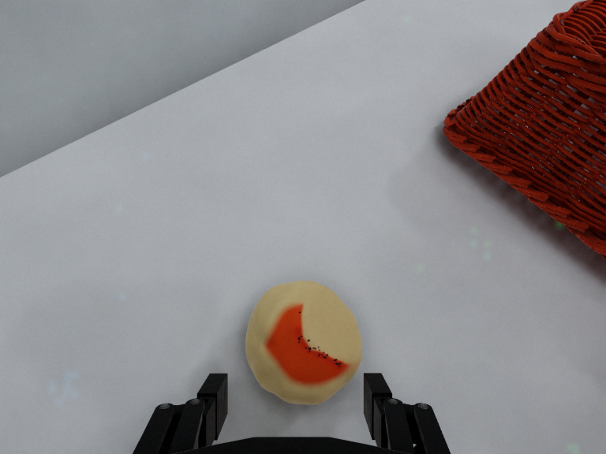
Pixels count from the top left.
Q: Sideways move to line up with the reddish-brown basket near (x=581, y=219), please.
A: right by 172 mm
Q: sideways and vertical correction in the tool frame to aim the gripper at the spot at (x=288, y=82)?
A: left by 10 mm / up by 201 mm
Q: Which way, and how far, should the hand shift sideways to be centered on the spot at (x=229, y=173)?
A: left by 52 mm
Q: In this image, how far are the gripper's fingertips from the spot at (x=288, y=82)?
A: roughly 261 mm
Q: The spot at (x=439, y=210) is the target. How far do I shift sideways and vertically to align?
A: right by 100 mm / up by 84 mm
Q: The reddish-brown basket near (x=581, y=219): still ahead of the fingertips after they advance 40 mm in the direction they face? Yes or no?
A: yes
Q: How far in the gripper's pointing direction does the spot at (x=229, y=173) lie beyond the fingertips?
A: roughly 115 mm
